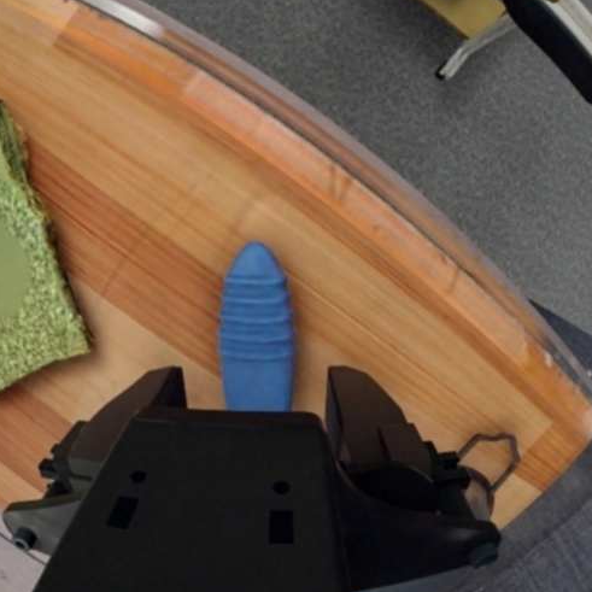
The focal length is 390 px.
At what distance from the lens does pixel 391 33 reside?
23.78 inches

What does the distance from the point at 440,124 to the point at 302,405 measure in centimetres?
69.8

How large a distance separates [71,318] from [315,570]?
0.117 meters

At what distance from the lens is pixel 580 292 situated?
2.529 feet

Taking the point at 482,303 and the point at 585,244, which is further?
the point at 585,244

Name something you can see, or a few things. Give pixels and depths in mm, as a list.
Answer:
- green folded cloth [1,297]: 110 mm
- spoon [269,381]: 113 mm

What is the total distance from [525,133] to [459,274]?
2.507 ft

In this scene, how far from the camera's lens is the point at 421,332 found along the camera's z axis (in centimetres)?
12.8

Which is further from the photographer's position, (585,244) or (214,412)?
(585,244)

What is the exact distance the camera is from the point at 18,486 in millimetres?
148

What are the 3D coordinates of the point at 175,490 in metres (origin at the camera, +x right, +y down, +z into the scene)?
(-0.012, 0.020, 0.035)

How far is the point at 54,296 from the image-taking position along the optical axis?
111mm

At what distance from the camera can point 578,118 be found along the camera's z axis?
2.132 ft

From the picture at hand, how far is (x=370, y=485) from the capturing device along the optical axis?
2.45 inches

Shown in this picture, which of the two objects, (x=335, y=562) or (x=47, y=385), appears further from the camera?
(x=47, y=385)

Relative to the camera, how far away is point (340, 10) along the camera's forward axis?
1.932ft

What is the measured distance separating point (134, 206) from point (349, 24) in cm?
70.1

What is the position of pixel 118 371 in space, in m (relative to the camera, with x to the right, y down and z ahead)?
(-0.064, 0.028, 0.129)
